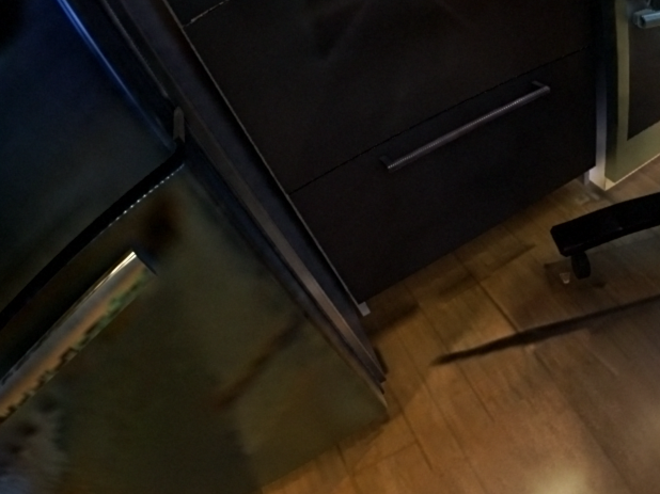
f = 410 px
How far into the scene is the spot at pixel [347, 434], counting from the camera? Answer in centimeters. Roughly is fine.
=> about 67 cm
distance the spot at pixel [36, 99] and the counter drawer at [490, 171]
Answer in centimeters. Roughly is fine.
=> about 73 cm
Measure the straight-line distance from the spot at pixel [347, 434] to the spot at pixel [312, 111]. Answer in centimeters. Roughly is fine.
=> about 54 cm
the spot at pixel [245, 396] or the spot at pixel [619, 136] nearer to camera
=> the spot at pixel [245, 396]
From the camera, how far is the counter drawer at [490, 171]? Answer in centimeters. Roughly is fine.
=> about 74 cm
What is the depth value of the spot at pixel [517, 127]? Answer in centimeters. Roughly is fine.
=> about 69 cm
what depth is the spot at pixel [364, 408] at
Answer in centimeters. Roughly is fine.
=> about 64 cm
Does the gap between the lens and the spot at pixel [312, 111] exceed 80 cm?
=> no
